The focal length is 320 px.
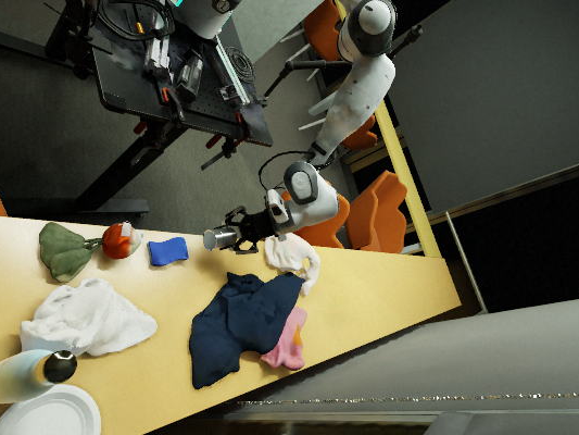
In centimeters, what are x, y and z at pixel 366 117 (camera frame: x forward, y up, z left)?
(83.3, 25.3, -19.4)

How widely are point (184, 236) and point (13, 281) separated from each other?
0.41 meters

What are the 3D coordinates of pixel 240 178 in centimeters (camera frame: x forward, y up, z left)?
(243.3, 29.2, 37.3)

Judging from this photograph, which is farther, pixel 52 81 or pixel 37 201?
pixel 52 81

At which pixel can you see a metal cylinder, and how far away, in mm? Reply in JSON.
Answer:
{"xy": [210, 238], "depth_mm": 913}

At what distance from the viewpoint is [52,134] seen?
1.46m

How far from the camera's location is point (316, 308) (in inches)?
51.33

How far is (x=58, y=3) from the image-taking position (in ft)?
5.65

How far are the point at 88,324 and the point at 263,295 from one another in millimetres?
509

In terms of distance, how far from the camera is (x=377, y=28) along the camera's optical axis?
28.43 inches

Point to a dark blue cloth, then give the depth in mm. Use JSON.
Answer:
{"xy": [250, 315], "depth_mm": 930}

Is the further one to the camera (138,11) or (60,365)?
(138,11)

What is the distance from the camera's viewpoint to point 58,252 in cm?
63.9

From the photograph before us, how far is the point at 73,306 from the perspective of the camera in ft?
1.98

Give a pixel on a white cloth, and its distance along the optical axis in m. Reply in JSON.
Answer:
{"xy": [98, 320], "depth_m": 0.607}

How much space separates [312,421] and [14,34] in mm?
2042

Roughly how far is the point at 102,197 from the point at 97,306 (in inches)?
32.63

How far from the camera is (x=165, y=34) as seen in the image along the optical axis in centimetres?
80.4

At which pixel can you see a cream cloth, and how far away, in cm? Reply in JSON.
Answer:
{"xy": [276, 252], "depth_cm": 118.0}

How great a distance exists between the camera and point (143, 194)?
1726mm

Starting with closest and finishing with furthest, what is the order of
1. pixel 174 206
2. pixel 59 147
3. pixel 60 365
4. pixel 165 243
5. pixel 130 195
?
pixel 60 365, pixel 165 243, pixel 59 147, pixel 130 195, pixel 174 206
